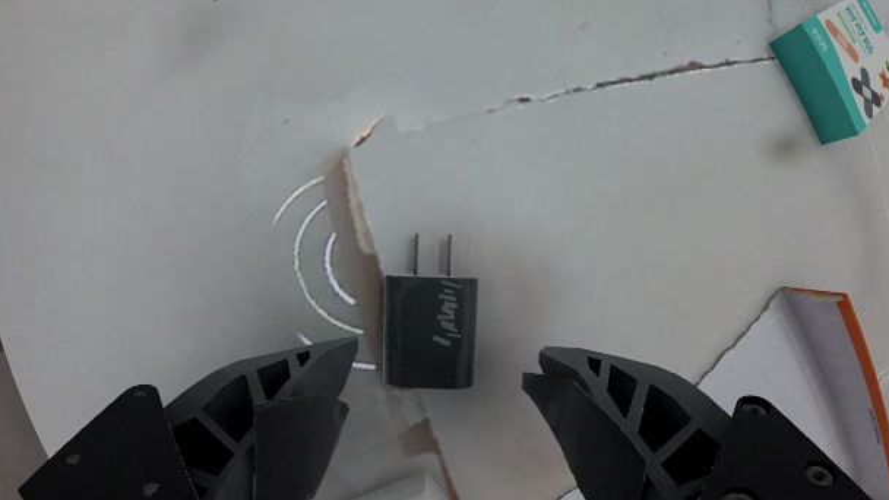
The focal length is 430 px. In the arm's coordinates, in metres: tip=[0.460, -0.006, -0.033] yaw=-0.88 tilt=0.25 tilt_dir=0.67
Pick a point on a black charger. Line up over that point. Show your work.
Black charger: pixel (418, 358)
Spot straight below the gripper: (445, 341)
Error right in the picture ~ -0.009 m
Error up in the picture ~ -0.007 m
Picture right, in the arm's axes = (cos(yaw), sin(yaw)) = (cos(-0.88), sin(-0.88)) = (0.637, -0.771)
Picture up, in the arm's axes = (-sin(yaw), cos(yaw)) = (0.771, 0.637)
Move = error right * picture right + error up * picture up = -0.009 * (0.637, -0.771) + (-0.007) * (0.771, 0.637) = (-0.011, 0.002) m
New position = tip + move = (0.460, -0.006) + (-0.011, 0.002) = (0.449, -0.004) m
Length of the move = sqrt((-0.011)**2 + 0.002**2) = 0.011 m
Lined up already (within 0.02 m)? 0.011 < 0.02, so yes
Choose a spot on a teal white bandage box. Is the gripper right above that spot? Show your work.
Teal white bandage box: pixel (845, 88)
Spot straight below the gripper: (445, 341)
Error right in the picture ~ 0.209 m
Error up in the picture ~ 0.121 m
Picture right, in the arm's axes = (cos(yaw), sin(yaw)) = (cos(-0.88), sin(-0.88)) = (0.637, -0.771)
Picture up, in the arm's axes = (-sin(yaw), cos(yaw)) = (0.771, 0.637)
Move = error right * picture right + error up * picture up = 0.209 * (0.637, -0.771) + 0.121 * (0.771, 0.637) = (0.226, -0.084) m
New position = tip + move = (0.460, -0.006) + (0.226, -0.084) = (0.686, -0.090) m
Length of the move = sqrt(0.226**2 + (-0.084)**2) = 0.241 m
Lined up (within 0.02 m)? 0.241 >= 0.02, so no
